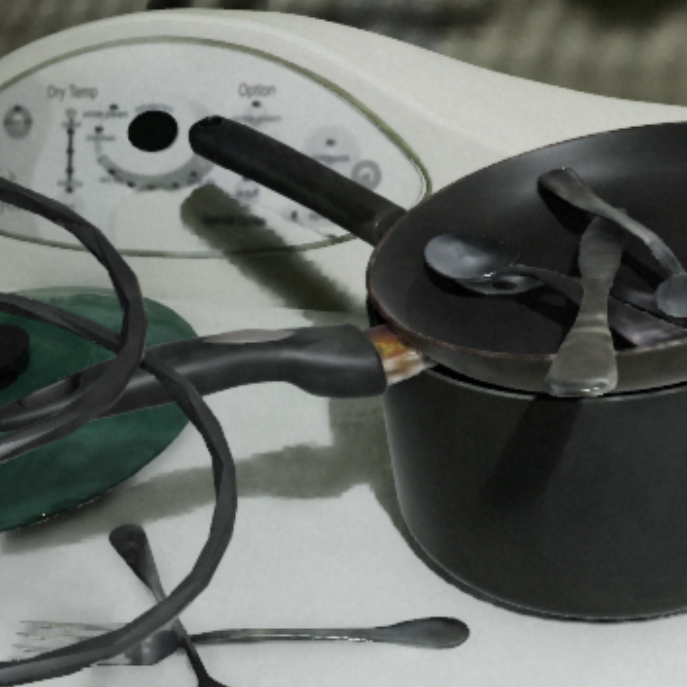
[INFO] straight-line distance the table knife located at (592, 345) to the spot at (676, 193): 8 inches
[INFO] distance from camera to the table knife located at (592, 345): 18 inches
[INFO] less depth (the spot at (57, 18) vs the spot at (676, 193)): The spot at (676, 193)
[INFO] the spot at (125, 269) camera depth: 12 inches
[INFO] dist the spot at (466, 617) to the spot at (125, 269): 13 inches
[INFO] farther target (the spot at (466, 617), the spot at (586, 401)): The spot at (466, 617)
